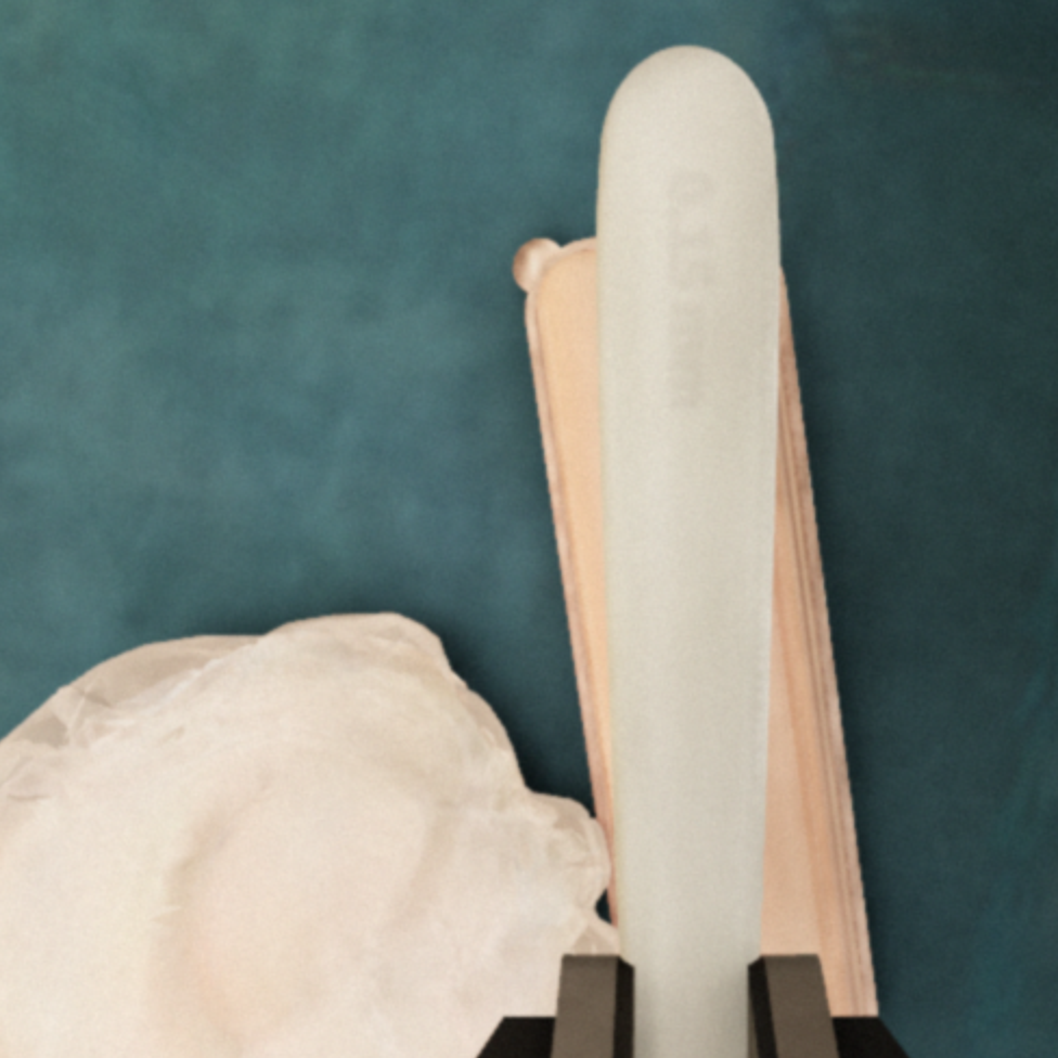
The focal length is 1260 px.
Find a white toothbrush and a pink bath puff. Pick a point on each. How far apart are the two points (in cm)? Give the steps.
White toothbrush: at (688, 365), depth ~ 10.7 cm
Pink bath puff: at (228, 1054), depth ~ 19.4 cm
Offset across the image ~ 11.3 cm
Depth offset = 19.4 - 10.7 = 8.7 cm
Total distance = sqrt(offset across the image**2 + depth offset**2) = sqrt(11.3**2 + 8.7**2) = 14.3 cm
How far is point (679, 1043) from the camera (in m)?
0.112
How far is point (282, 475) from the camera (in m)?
0.264
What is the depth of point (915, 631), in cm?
25.0
